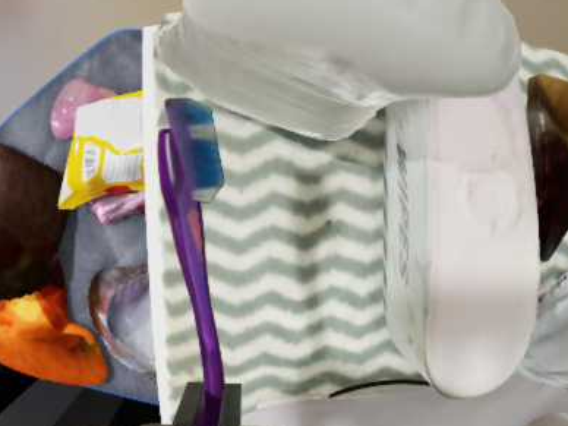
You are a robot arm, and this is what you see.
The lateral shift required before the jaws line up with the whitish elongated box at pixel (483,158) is 116 mm right.
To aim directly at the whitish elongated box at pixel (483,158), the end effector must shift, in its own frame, up.
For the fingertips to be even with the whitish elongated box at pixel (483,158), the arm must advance 23 mm.
